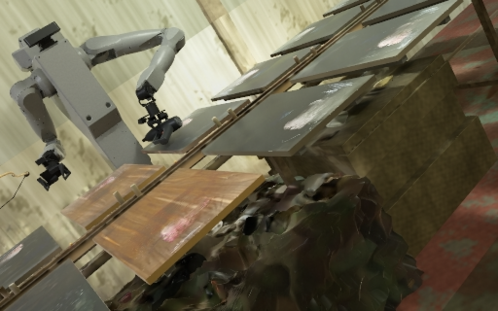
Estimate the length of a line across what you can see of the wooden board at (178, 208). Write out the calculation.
Real size ≈ 41.0 cm
Edges: (120, 262), (220, 171)
Apparent size = sqrt((220 - 120)^2 + (262 - 171)^2) = 135 px
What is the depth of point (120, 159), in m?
2.560
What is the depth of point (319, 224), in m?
1.747
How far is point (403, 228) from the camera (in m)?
2.054
